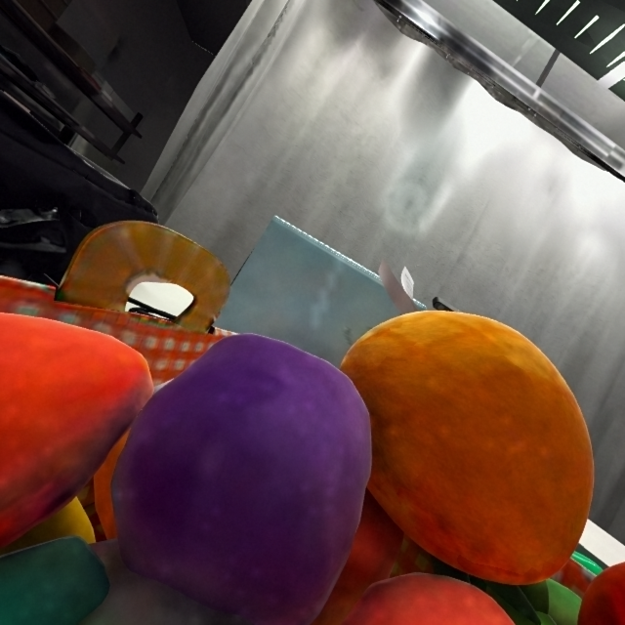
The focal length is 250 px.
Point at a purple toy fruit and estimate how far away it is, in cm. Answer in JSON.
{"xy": [241, 435], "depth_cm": 4.7}
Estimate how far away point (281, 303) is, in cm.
24.3
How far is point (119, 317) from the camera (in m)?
0.107
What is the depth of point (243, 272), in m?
0.243
